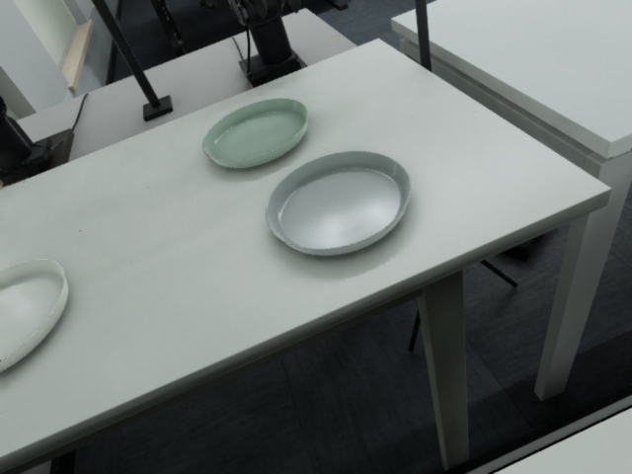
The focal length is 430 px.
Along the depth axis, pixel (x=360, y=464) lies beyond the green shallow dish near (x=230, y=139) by 10.8 inches.
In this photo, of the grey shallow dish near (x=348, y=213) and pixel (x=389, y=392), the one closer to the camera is the grey shallow dish near (x=348, y=213).
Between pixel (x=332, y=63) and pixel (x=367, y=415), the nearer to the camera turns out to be pixel (x=332, y=63).
